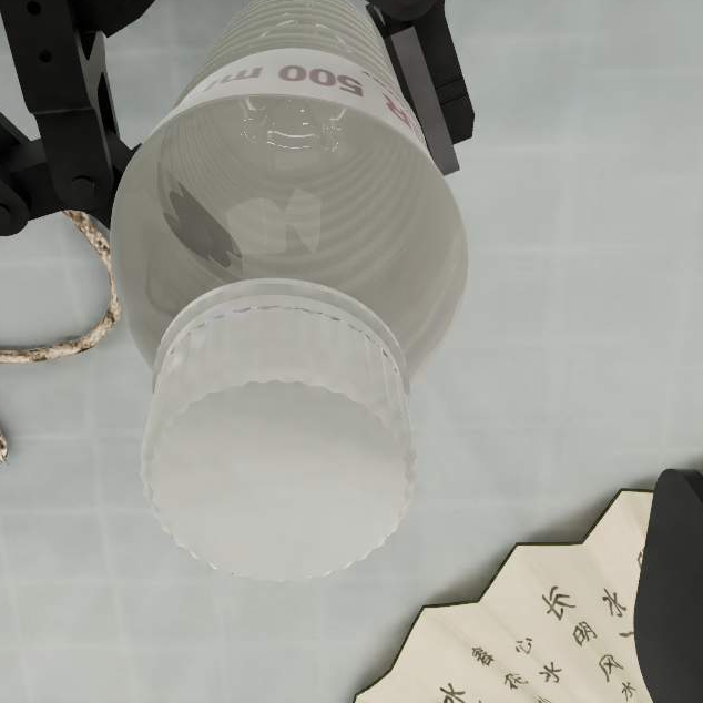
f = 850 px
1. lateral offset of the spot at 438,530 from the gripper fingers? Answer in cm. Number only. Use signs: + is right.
5.5
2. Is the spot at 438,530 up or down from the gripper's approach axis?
down
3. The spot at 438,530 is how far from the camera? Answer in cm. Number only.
36.7
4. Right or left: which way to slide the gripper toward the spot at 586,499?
right
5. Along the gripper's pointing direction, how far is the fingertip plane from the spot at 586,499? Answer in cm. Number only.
24.1
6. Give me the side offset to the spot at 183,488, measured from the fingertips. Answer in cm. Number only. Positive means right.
-1.0
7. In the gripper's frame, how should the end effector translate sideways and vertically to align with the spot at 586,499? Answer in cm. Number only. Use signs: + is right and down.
11.7, 16.8
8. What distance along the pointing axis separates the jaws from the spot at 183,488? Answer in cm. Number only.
1.3
